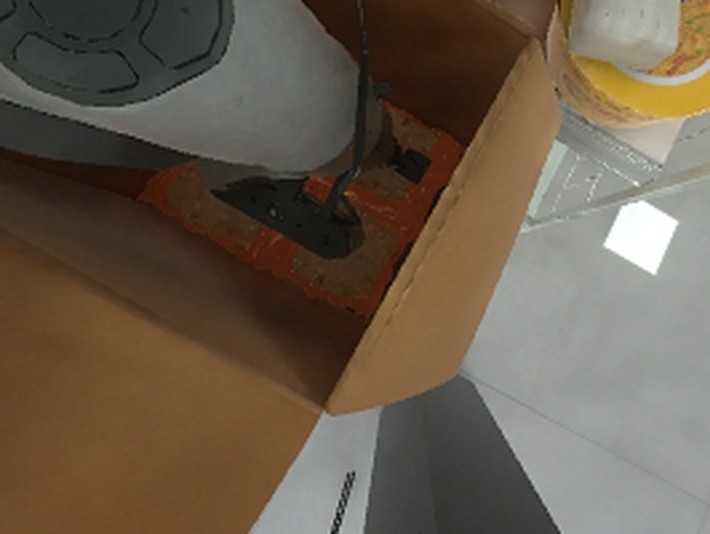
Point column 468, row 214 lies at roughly 23.0 centimeters from the camera.
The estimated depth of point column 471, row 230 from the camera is 23.8 centimeters.
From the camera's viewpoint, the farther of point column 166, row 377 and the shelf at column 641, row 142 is the shelf at column 641, row 142.
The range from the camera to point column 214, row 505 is 17.5 centimeters.
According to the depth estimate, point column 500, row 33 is 23.0 centimeters from the camera.
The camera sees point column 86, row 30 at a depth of 14.1 centimeters.
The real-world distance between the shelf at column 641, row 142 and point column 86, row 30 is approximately 36.5 centimeters.
